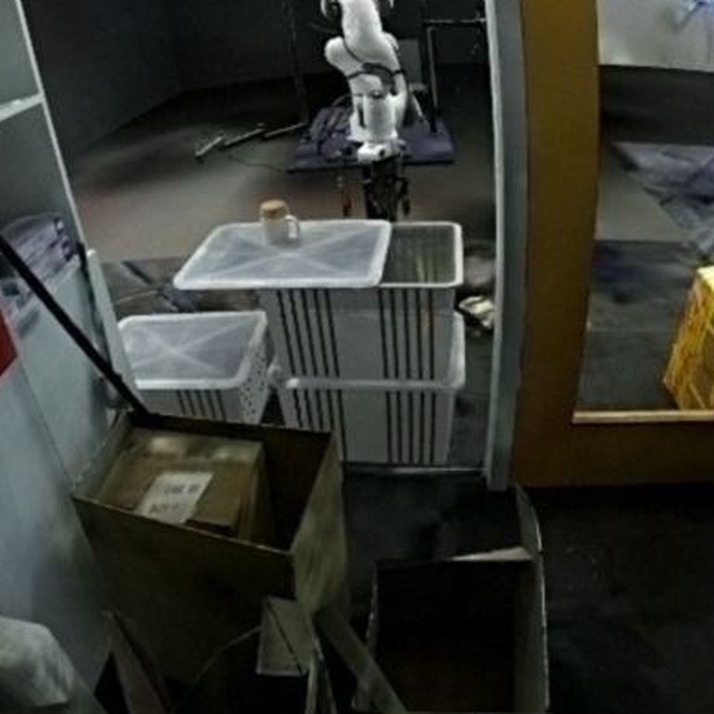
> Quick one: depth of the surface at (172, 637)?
1.23m
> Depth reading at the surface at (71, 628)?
1.22m
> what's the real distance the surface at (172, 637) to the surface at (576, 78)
1.46m
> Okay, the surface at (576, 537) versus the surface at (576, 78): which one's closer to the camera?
the surface at (576, 78)
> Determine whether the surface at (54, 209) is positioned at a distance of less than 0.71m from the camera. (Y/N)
N
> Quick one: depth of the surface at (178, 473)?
1.20m
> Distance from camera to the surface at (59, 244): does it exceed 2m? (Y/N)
N
